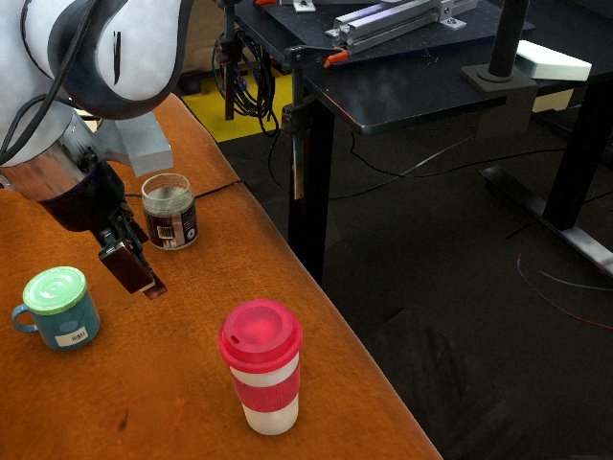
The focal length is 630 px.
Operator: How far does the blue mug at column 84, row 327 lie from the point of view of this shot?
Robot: Roughly 0.90 m.
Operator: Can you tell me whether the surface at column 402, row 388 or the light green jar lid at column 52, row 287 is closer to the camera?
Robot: It's the light green jar lid at column 52, row 287.
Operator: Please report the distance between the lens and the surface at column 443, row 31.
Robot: Around 1.05 m.
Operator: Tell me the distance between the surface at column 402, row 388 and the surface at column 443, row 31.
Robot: I get 0.77 m.
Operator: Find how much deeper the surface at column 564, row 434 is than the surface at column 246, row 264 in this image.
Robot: The gap is 0.28 m.
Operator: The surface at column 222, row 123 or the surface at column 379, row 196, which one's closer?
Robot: The surface at column 379, row 196 is closer to the camera.
